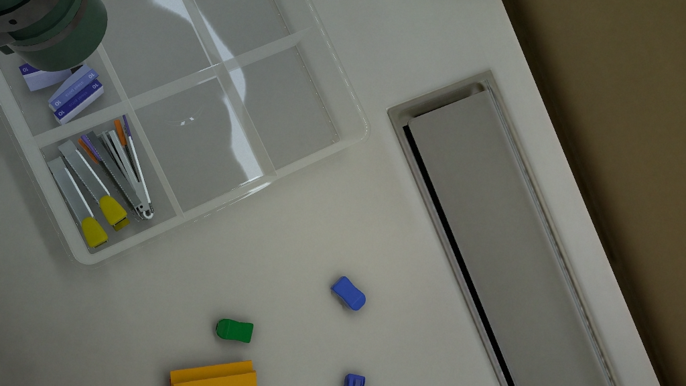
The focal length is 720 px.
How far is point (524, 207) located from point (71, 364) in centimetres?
49.8

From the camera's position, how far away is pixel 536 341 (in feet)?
2.623

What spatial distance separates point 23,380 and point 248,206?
10.19 inches

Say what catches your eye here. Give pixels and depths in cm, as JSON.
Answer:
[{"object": "blue staple box", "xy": [70, 91], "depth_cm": 66.1}, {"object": "blue pencil sharpener", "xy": [347, 294], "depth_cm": 72.9}]

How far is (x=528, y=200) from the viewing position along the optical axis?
0.816 metres

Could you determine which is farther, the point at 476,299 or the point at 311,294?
the point at 476,299

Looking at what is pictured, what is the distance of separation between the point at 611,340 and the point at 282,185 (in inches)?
16.53

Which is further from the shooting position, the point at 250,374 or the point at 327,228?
the point at 327,228

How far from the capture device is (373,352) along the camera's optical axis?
746 millimetres

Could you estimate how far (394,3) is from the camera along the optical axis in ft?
2.615

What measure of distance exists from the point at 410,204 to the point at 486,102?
151 mm

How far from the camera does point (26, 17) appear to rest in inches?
15.87

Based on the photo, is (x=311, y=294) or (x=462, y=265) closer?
(x=311, y=294)

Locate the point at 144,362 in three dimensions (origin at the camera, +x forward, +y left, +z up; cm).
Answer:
(68.1, 18.7, -16.0)

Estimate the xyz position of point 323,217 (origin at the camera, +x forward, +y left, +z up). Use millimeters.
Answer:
(746, 20, -25)

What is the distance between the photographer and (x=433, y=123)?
79.3 cm

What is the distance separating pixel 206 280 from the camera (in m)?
0.706

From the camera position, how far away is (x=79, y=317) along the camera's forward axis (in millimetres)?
669
